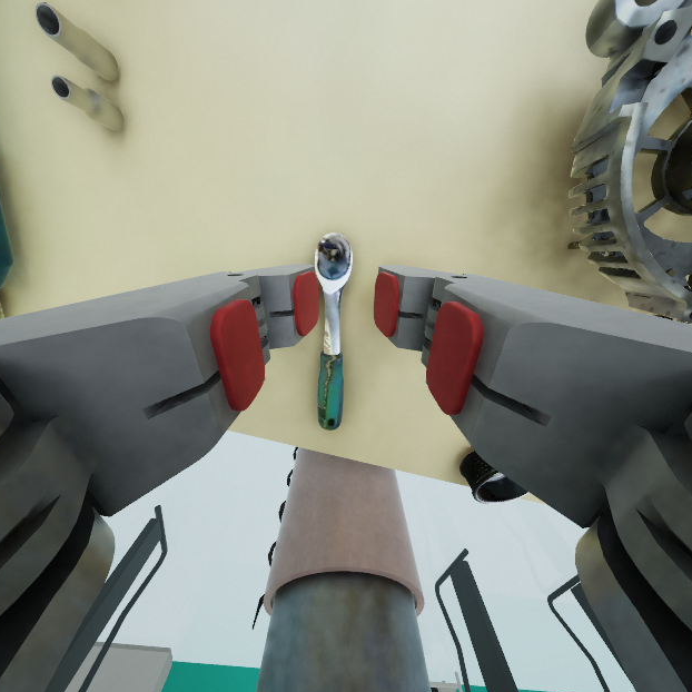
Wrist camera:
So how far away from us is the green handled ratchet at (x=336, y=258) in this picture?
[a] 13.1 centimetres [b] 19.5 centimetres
[a]

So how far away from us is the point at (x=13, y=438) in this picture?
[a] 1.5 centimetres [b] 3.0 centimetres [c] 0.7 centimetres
[b]

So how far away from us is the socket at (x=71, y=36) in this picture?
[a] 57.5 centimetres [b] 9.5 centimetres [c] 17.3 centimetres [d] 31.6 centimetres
[b]

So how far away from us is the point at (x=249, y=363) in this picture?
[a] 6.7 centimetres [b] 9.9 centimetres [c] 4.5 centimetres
[a]

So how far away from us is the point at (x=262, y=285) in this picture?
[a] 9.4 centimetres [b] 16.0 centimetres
[a]

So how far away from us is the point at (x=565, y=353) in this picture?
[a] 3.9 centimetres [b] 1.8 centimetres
[a]

